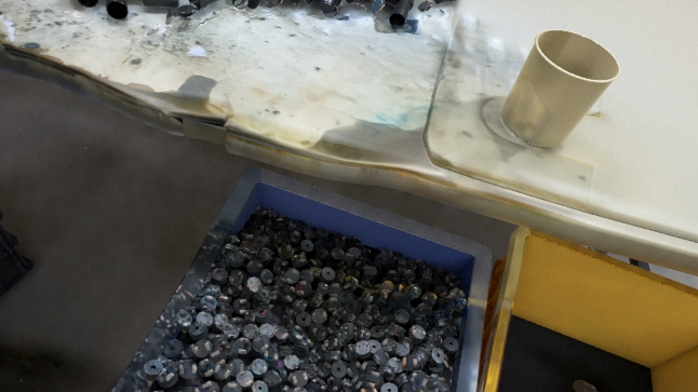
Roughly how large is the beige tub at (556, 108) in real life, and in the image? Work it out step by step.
Physical span ≈ 13.8 cm
Opposite edges: (533, 144), (586, 38)
Span in the image = √((586 − 533)² + (144 − 38)²) = 119 px
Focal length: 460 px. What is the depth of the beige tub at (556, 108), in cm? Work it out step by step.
Distance = focal length × physical span ÷ span in the image = 460 × 13.8 ÷ 119 = 53.3 cm
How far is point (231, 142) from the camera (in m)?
0.529
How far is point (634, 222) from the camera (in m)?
0.531
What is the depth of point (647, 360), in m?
0.822
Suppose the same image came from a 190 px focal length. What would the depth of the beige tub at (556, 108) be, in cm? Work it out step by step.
Distance = focal length × physical span ÷ span in the image = 190 × 13.8 ÷ 119 = 22.0 cm
